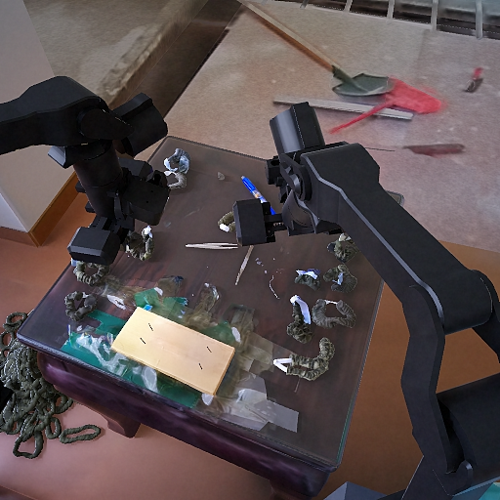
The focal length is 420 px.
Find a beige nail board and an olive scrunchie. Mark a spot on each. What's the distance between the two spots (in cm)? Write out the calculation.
Beige nail board: pixel (150, 339), depth ≈ 68.7 cm
Olive scrunchie: pixel (325, 354), depth ≈ 67.4 cm
Difference across the image ≈ 28.4 cm
Depth difference = 68.7 - 67.4 = 1.3 cm
Distance = √(difference across the image² + depth difference²) = √(28.4² + 1.3²) = 28.4 cm
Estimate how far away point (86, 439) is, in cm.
117.9
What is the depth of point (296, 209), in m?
0.49
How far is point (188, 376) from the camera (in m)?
0.65
